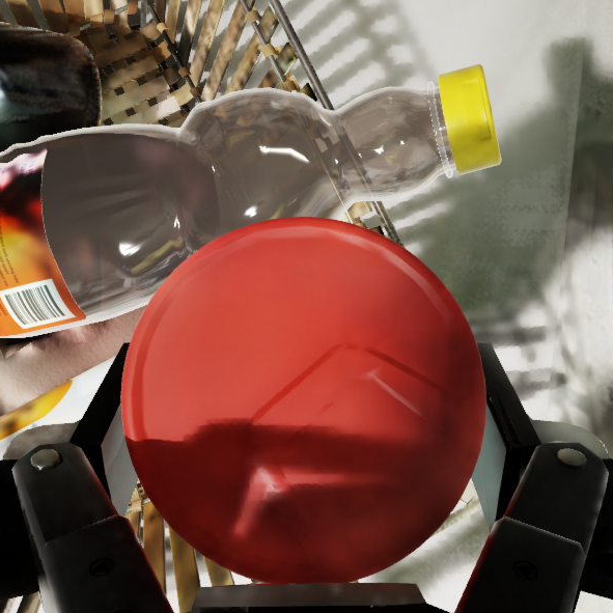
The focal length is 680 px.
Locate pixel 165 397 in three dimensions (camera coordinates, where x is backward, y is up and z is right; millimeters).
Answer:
(-117, -16, -24)

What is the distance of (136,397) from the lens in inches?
4.62

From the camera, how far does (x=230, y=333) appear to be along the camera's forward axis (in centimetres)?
11.9

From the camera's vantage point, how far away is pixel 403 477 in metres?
0.113

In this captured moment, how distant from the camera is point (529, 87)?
0.391m

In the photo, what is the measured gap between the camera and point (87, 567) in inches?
3.36

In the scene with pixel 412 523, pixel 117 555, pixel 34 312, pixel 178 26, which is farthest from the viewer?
pixel 178 26

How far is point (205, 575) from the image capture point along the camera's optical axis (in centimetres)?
35.7

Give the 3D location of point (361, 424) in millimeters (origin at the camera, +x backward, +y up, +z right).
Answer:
(-115, -20, 9)

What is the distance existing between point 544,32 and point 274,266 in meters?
0.344

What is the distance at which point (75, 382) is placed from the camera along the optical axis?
31.1 centimetres

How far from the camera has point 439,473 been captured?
0.369 ft

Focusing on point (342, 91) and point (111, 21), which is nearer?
point (111, 21)

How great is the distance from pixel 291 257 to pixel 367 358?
22 millimetres

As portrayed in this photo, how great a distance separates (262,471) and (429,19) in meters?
0.342

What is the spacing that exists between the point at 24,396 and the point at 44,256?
0.342 ft

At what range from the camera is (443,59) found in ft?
1.264

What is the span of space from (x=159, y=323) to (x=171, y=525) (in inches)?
1.34

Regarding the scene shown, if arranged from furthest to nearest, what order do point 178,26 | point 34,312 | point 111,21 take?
point 178,26 > point 111,21 > point 34,312

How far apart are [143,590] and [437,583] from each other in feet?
1.062

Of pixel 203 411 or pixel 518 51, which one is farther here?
pixel 518 51

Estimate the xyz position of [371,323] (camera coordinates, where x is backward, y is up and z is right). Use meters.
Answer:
(-0.118, -0.003, 0.011)

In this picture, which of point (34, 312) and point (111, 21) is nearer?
point (34, 312)
